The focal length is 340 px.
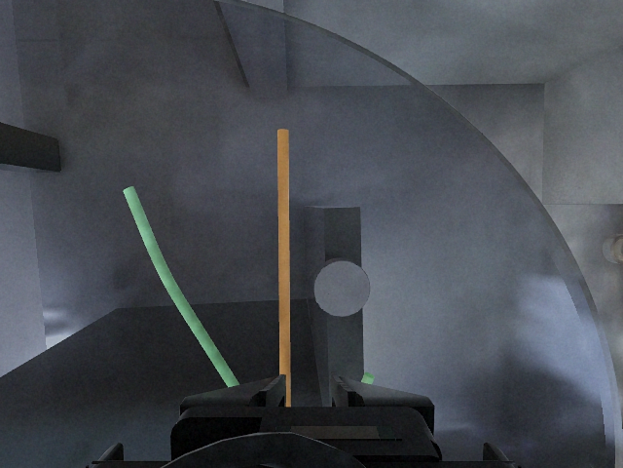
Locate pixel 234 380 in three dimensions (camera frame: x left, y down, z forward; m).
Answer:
(0.044, 0.083, 0.194)

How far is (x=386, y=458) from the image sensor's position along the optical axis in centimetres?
7.9

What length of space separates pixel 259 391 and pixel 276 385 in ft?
0.073

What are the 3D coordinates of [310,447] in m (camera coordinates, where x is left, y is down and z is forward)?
(0.000, 0.040, 0.065)

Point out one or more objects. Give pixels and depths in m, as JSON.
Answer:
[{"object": "orange rod", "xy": [282, 205], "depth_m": 0.184}, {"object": "green rod", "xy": [153, 248], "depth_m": 0.185}]

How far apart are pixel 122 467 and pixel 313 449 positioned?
4.7cm

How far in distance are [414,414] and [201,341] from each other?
0.430 ft

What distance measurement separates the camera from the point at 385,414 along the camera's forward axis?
0.095 metres

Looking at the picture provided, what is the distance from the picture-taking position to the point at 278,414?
0.095 meters

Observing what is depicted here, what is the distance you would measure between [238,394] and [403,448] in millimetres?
52

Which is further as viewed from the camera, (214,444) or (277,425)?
(277,425)

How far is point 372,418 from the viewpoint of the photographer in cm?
9.3

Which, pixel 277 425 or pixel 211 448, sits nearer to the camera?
pixel 211 448

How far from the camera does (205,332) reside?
19.2cm

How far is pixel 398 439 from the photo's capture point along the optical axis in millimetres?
84

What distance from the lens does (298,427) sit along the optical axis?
0.088 meters

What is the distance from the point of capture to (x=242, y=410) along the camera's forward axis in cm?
9.6

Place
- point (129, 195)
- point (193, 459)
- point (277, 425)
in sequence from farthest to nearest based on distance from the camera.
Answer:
point (129, 195) > point (277, 425) > point (193, 459)
